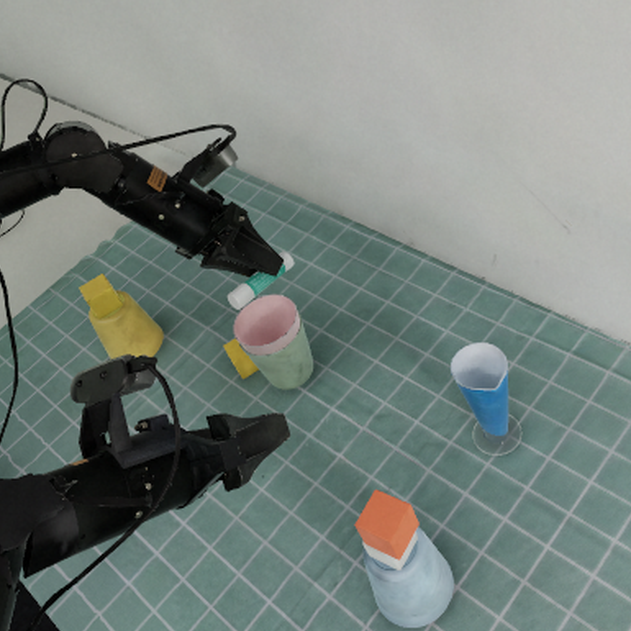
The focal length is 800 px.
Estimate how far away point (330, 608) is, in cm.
75.9
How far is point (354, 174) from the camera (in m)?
1.064
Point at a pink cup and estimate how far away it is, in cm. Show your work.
Location: (251, 323)
Opposite edges: (240, 344), (294, 304)
Span in the image = √((294 − 240)² + (344 − 304)²) = 67 px
Real span ≈ 7.8 cm
Distance = focal length × real span ÷ span in the image = 800 × 7.8 ÷ 67 = 93.1 cm
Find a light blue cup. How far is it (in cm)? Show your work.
Location: (413, 590)
Opposite edges: (374, 594), (448, 565)
Span in the image = √((448 − 374)² + (594 − 565)²) = 79 px
Real span ≈ 7.4 cm
Distance = focal length × real span ÷ span in the image = 800 × 7.4 ÷ 79 = 74.9 cm
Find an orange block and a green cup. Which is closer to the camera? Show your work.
Orange block: pixel (395, 515), depth ≈ 65.1 cm
Green cup: pixel (285, 371), depth ≈ 92.2 cm
Comparison: 65.1 < 92.2
Answer: orange block
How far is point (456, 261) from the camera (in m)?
1.030
